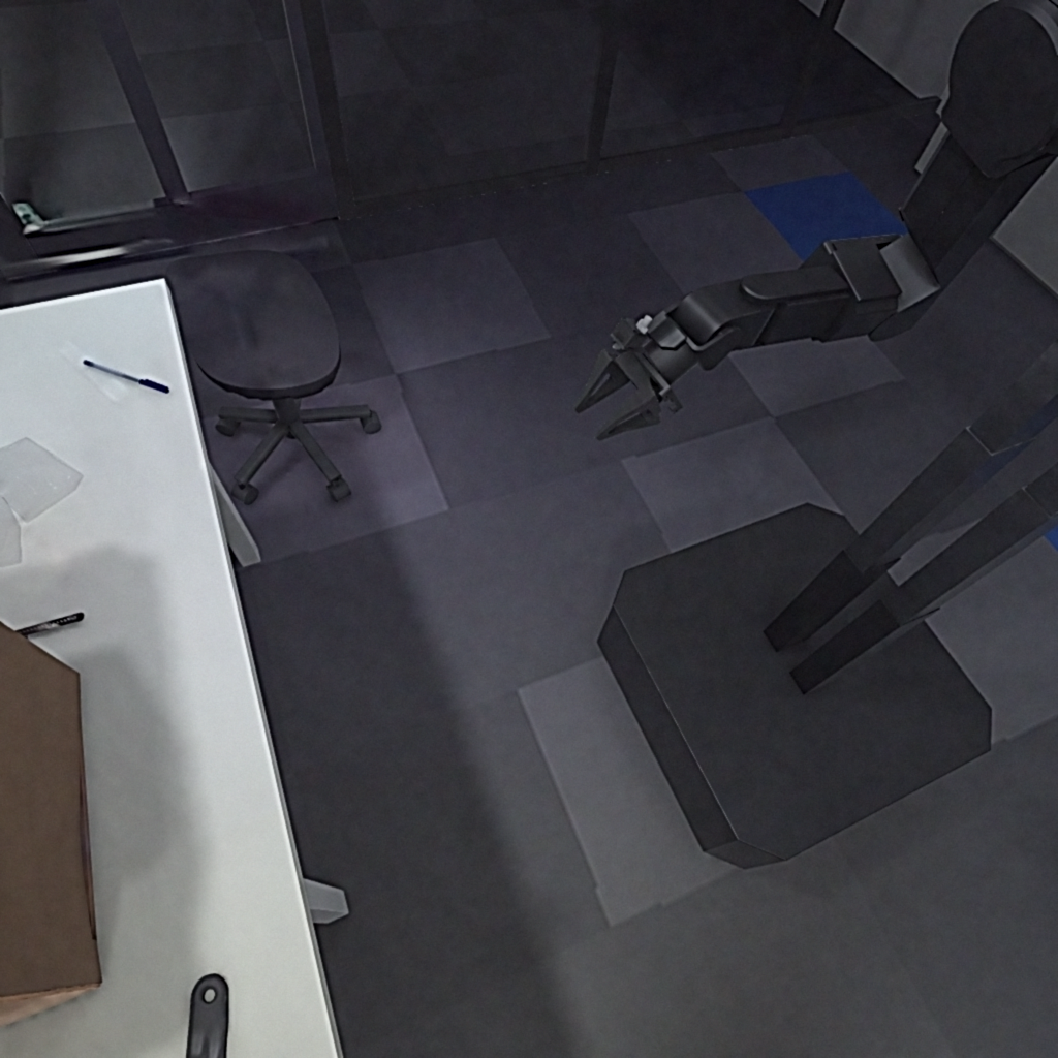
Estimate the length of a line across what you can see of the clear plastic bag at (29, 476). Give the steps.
True size: about 8.5 cm
Edge pixels: (4, 501), (53, 454)
Size in the image = sqrt((53 - 4)^2 + (501 - 454)^2) = 68 px
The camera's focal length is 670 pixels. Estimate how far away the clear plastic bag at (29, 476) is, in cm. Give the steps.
Depth = focal length * true size / size in the image = 670 * 8.5 / 68 = 83.8 cm
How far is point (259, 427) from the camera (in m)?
1.867
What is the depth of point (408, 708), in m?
1.503
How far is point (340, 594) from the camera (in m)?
1.630
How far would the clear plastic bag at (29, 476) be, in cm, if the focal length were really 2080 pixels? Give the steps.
Depth = focal length * true size / size in the image = 2080 * 8.5 / 68 = 260.0 cm
